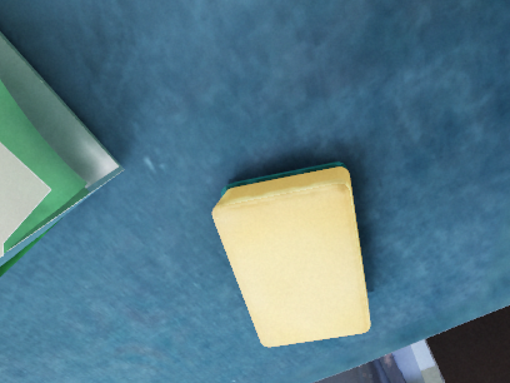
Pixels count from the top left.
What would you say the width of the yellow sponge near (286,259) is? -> 2.8 in.
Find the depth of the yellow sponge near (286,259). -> 7.3 in.
